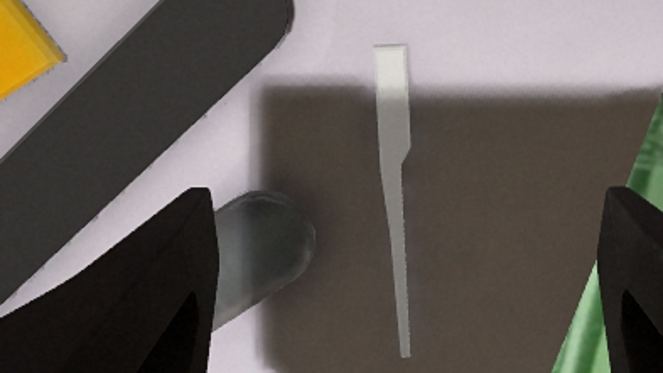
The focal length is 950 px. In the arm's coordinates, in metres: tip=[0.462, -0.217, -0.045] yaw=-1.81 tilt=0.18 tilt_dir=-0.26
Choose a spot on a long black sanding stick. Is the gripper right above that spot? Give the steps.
Long black sanding stick: at (110, 120)
Where the gripper would land: (404, 88)
Gap right in the image ≈ -0.056 m
Gap up in the image ≈ -0.004 m
Image right, in the arm's axes = (cos(yaw), sin(yaw)) = (cos(-1.81), sin(-1.81)) = (-0.237, -0.972)
Image up, in the arm's axes = (-sin(yaw), cos(yaw)) = (0.972, -0.237)
Move = gap right × image right + gap up × image up = -0.056 × (-0.237, -0.972) + (-0.004) × (0.972, -0.237) = (0.009, 0.055) m
Goal = tip + move = (0.462, -0.217) + (0.009, 0.055) = (0.471, -0.162) m
Length of the move = √(0.009² + 0.055²) = 0.056 m
Lined up (within 0.02 m)? 0.056 ≥ 0.02, so no
